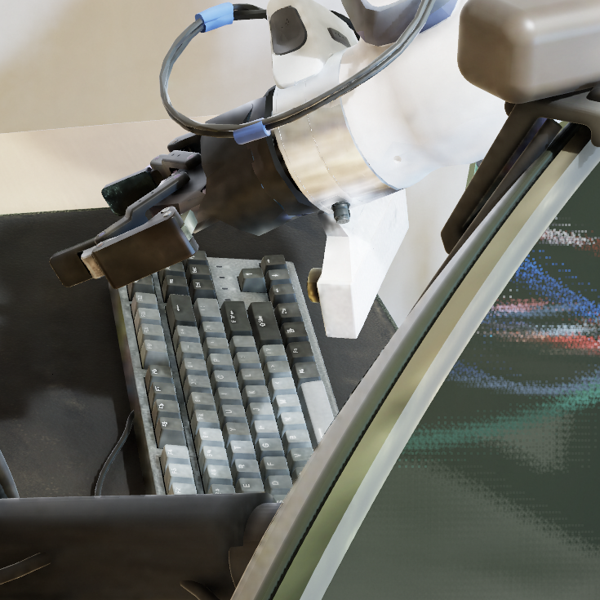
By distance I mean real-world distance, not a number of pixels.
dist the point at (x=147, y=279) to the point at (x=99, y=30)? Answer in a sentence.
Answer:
distance from the point at (x=147, y=279) to the point at (x=99, y=30) is roughly 0.65 m
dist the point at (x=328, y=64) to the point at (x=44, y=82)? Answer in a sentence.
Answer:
distance from the point at (x=328, y=64) to the point at (x=44, y=82) is roughly 0.90 m
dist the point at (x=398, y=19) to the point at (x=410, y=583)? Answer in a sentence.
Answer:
distance from the point at (x=398, y=19) to the point at (x=410, y=583) is roughly 0.67 m
